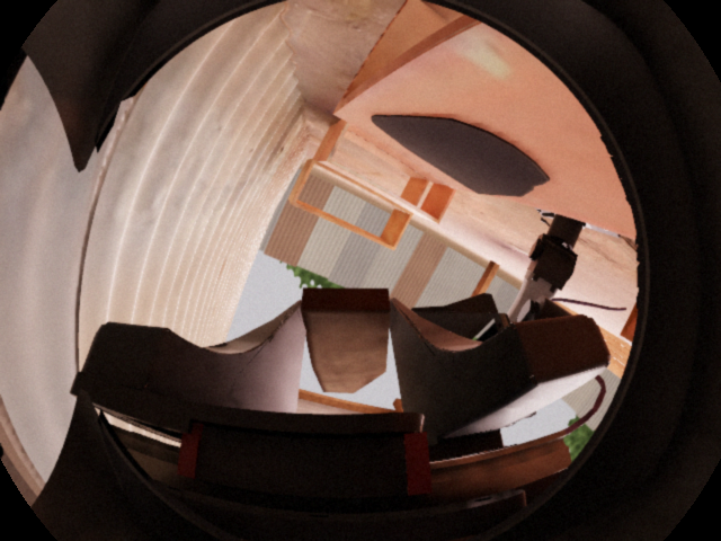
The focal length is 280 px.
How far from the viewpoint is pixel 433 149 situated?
0.526 feet

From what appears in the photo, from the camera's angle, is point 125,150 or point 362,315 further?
point 125,150

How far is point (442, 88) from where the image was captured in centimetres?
8.9

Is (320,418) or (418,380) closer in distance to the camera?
(320,418)

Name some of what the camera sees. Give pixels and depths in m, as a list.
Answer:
- open wooden box [386,237]: 1.038 m
- wood strip [343,358]: 0.180 m

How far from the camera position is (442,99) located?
0.10m

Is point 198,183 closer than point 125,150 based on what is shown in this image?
No

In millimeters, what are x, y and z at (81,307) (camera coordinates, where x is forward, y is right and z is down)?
(199, -310, 41)

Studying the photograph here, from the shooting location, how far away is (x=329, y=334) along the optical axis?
15.1 cm

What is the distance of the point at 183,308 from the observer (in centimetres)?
61.5

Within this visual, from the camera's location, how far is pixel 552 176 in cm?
10.4

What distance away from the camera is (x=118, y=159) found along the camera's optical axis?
0.580 ft

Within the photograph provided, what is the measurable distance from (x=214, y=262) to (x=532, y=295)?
0.81m

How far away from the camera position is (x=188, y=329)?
72.6cm

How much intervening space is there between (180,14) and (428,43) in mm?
91

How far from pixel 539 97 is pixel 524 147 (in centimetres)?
3.9

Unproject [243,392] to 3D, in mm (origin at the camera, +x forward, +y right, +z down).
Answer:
(65, -31, 33)

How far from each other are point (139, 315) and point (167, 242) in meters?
0.14
